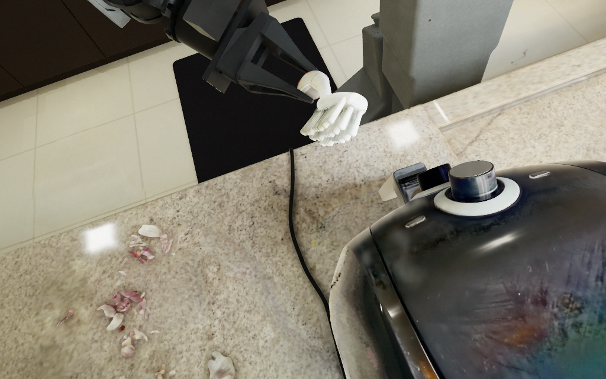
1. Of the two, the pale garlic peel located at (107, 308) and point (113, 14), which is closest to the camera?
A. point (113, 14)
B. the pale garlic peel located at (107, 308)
A
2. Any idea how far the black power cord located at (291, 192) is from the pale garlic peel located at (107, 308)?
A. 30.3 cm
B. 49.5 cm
A
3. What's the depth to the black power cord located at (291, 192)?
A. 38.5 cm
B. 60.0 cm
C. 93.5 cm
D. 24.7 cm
B
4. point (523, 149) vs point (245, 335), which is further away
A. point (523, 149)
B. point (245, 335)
A
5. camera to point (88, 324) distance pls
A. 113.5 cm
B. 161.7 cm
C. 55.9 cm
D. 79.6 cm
C
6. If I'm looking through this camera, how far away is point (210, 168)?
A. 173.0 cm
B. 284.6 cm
A
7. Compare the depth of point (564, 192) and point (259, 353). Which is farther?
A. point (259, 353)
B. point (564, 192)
A
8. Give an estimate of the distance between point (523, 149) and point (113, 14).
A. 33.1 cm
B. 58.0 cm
B
